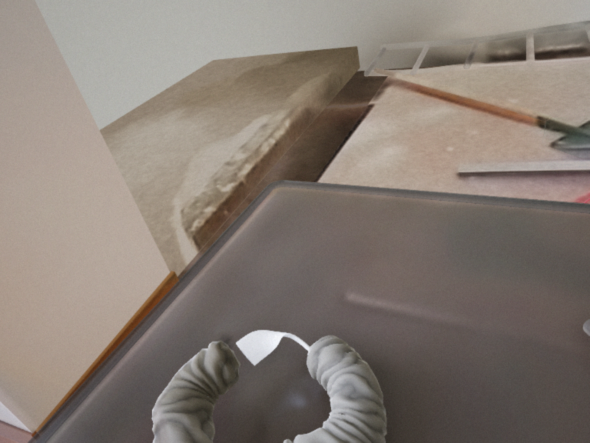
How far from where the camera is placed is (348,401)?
126mm

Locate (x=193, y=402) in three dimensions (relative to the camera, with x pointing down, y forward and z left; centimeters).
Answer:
(5.6, 13.4, 3.1)

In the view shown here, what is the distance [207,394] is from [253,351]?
0.02 m

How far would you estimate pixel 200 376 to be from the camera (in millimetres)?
140

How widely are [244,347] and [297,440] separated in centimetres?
4.0

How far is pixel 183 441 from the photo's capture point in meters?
0.12

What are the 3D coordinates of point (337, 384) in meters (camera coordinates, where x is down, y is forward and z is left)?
(0.050, 0.134, -0.013)

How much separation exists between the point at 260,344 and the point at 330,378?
2.9 centimetres

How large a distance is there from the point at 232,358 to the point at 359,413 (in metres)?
0.05

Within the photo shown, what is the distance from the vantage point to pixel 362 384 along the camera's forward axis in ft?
0.43

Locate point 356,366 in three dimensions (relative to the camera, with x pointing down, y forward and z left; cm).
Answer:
(4.6, 13.7, -2.0)

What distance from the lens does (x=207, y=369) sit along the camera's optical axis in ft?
0.47

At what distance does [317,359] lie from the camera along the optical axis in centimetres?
14.6

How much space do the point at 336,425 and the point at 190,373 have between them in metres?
0.05

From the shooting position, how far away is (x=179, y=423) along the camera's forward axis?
0.13 m

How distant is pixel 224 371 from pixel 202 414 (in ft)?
0.05

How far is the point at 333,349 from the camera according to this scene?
5.68 inches

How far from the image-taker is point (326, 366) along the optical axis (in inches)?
5.58
